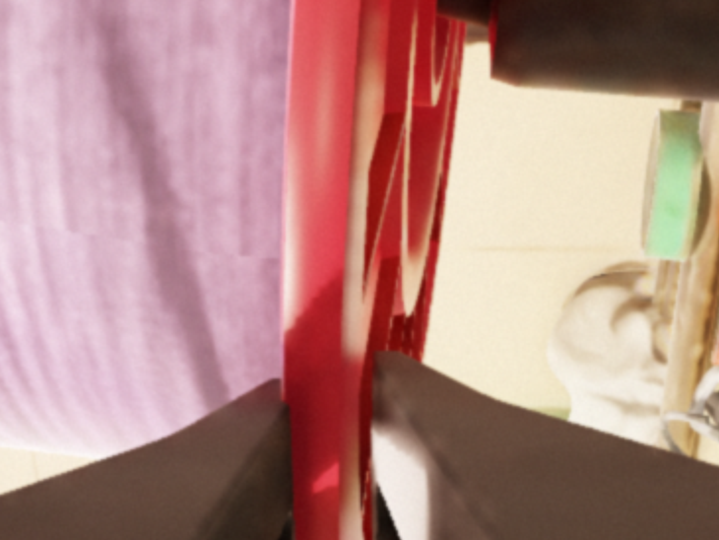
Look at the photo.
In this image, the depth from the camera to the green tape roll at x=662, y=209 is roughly 69 centimetres.
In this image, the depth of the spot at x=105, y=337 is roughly 12 centimetres.
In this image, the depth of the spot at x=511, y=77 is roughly 17 centimetres.
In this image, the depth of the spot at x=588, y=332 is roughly 84 centimetres.
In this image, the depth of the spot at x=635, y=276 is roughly 85 centimetres.
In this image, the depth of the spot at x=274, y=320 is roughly 12 centimetres.
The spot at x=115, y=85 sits 11 centimetres from the camera.
